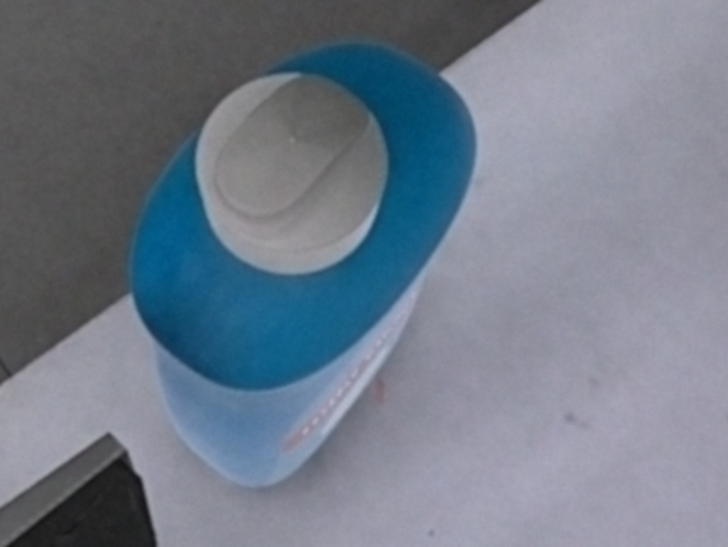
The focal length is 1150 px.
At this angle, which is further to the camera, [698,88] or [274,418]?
[698,88]

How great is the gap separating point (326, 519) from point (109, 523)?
21.3cm

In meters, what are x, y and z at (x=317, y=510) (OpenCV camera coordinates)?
(-0.015, 0.074, 0.360)

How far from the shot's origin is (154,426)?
1.193 feet

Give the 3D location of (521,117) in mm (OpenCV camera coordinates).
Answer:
(54, -54, 402)

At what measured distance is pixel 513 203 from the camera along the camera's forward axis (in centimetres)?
39.3

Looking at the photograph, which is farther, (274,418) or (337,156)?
(274,418)

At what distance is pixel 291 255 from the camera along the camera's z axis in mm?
191

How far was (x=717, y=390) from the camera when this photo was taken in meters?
0.38

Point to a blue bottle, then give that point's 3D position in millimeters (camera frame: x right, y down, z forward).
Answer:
(204,308), at (-29, 6, 207)

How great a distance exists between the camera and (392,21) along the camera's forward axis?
2.578 ft

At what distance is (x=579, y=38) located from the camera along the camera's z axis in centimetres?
41.3

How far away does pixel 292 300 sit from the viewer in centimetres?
20.4

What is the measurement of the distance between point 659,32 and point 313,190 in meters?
0.27

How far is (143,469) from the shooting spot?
1.180 feet

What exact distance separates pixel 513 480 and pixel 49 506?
0.792 feet

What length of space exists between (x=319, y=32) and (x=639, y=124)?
411 millimetres
